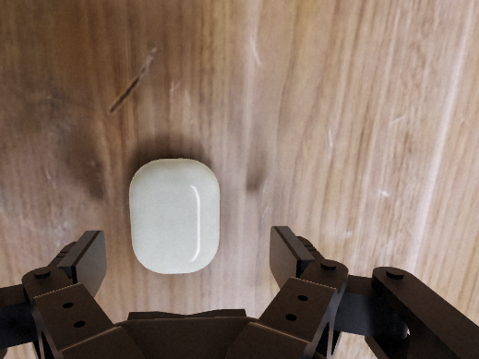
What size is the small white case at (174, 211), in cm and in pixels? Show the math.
Real size ≈ 5.8 cm
Opposite edges: (174, 158), (174, 273)
Apparent size = 273 - 158 = 115 px
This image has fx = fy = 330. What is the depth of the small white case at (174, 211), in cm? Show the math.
Distance = focal length × real size / apparent size = 330 × 5.8 / 115 = 16.6 cm
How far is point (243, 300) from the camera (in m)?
0.200
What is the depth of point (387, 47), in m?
0.166
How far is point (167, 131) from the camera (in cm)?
17.1
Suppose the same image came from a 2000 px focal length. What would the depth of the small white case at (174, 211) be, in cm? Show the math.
Distance = focal length × real size / apparent size = 2000 × 5.8 / 115 = 100.9 cm
